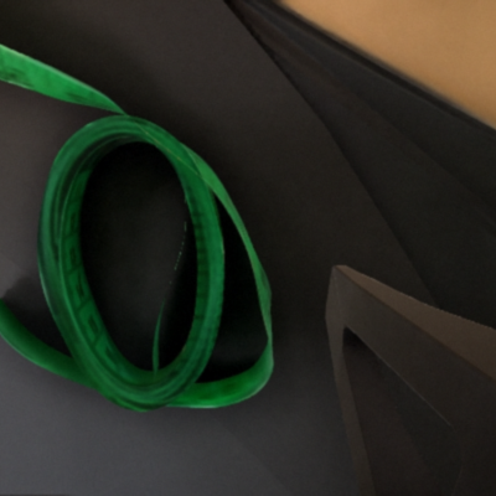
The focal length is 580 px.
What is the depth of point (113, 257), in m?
0.169
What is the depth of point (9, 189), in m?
0.168
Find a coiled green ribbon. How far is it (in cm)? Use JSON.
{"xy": [66, 268], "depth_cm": 15.5}
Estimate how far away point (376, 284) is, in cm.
10.8
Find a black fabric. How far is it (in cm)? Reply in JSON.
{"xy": [299, 56], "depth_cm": 17.0}
